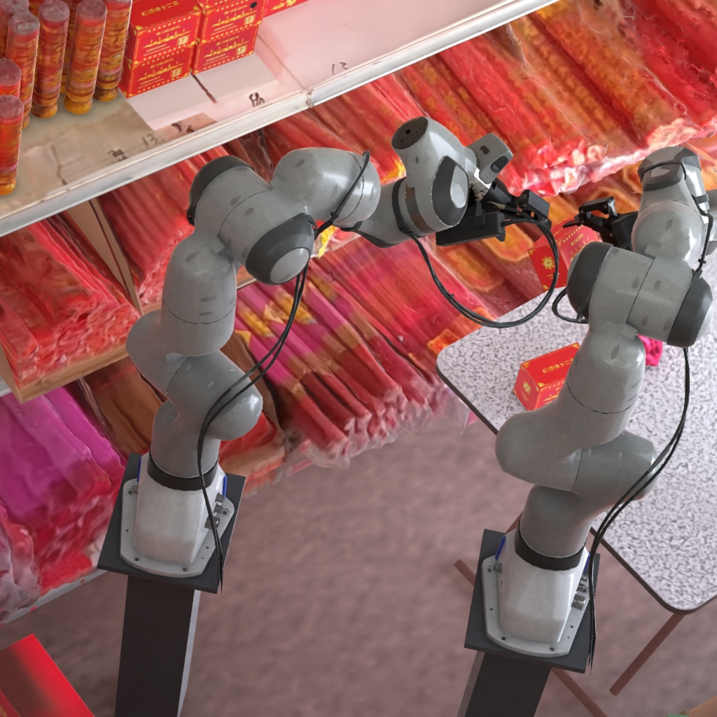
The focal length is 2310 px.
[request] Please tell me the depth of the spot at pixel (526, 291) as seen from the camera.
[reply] 15.6 ft
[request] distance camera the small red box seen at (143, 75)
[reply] 12.3 ft
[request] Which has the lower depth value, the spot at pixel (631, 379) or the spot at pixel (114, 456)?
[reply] the spot at pixel (631, 379)
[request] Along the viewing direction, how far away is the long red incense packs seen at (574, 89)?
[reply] 14.8 ft
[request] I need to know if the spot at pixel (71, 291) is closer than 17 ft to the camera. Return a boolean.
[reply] true
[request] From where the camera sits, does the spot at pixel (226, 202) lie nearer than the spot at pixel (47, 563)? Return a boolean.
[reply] true
